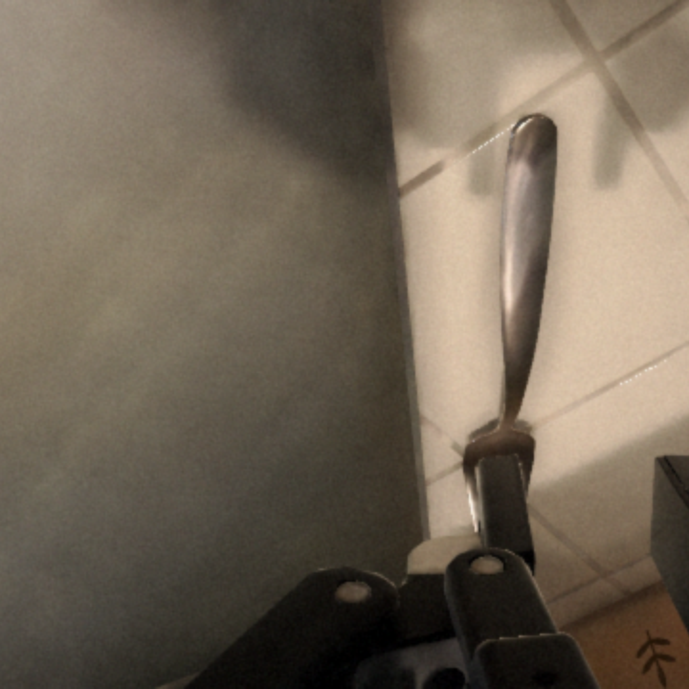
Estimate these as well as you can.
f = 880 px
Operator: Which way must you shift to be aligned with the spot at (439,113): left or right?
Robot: Looks like left.
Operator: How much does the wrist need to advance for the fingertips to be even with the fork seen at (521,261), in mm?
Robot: 98 mm more.
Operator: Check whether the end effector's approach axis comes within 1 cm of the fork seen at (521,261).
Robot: no
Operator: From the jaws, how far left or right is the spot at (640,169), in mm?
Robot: Looks like 29 mm right.
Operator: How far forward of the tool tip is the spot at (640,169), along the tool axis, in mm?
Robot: Roughly 98 mm.
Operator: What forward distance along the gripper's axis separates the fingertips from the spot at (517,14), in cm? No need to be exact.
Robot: 7 cm along the approach axis.
